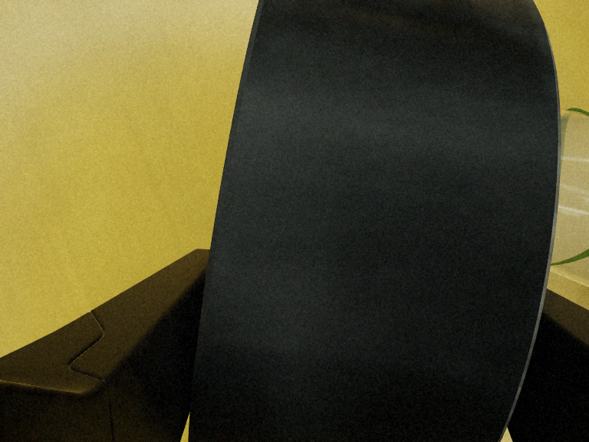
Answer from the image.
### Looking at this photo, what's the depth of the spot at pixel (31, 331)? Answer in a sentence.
Judging by eye, the spot at pixel (31, 331) is 0.228 m from the camera.

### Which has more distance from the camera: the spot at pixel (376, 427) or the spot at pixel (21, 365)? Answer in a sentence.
Of the spot at pixel (21, 365) and the spot at pixel (376, 427), the camera is farther from the spot at pixel (376, 427).

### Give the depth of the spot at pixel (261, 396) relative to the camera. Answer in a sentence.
In camera coordinates, the spot at pixel (261, 396) has a depth of 0.086 m.

